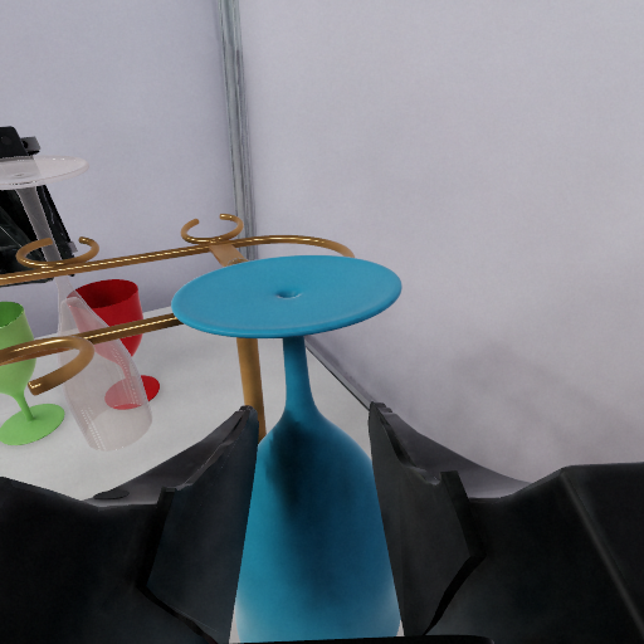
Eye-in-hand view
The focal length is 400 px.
Who is nearer to the camera, the spot at (517, 106) or the gold wine glass rack seen at (219, 249)? the gold wine glass rack seen at (219, 249)
Give the depth of the spot at (580, 361) relative to the camera. 33.8 cm
Determine whether the spot at (122, 64) is positioned at a distance of less than 100 cm from the camera. Reply YES or NO. YES
I'd like to know the distance between the gold wine glass rack seen at (219, 249) and the spot at (580, 361). 31.0 cm
Tell me how far into the scene the spot at (510, 135) sits, measured from the camera. 34.0 cm
depth of the spot at (44, 423) 53.8 cm
